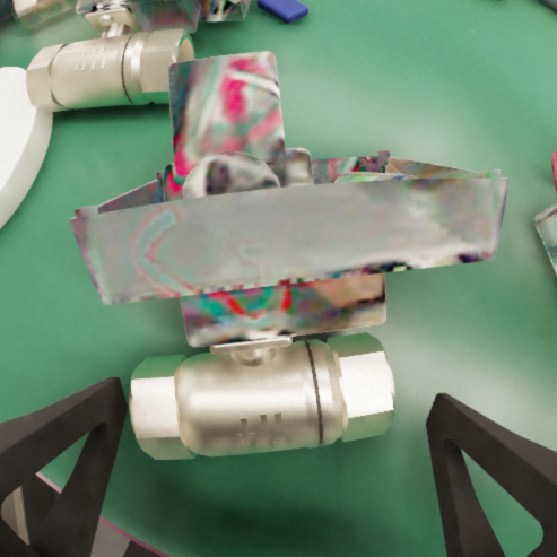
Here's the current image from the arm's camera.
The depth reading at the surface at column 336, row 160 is 13.4cm.
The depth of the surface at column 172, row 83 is 7.6cm.
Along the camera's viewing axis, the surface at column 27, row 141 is 13.1cm out.
